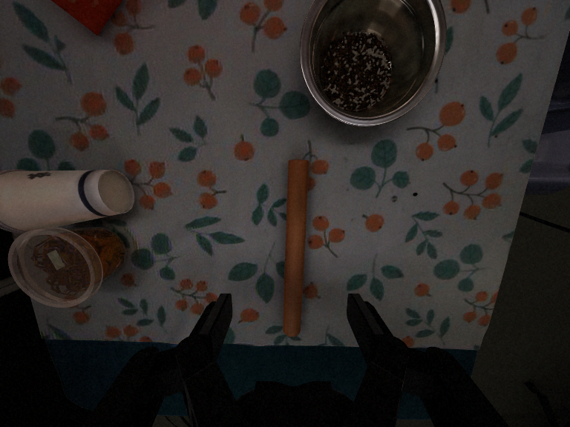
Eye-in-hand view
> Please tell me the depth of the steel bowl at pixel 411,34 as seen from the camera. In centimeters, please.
~18.5 cm.
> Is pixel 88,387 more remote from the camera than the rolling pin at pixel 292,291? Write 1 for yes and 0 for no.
1
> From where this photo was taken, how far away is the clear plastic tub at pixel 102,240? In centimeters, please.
~22.8 cm.
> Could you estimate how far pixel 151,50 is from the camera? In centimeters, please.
~21.3 cm.
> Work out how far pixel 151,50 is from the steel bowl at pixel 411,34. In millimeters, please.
~282 mm.
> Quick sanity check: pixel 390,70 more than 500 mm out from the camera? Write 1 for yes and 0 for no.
0
